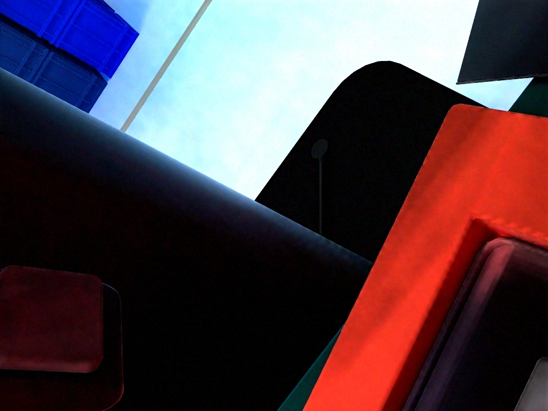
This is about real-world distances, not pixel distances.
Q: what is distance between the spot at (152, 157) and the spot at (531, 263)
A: 20.7 cm
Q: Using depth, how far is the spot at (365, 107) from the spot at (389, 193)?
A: 13.5 cm
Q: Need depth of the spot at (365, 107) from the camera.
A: 74.1 cm
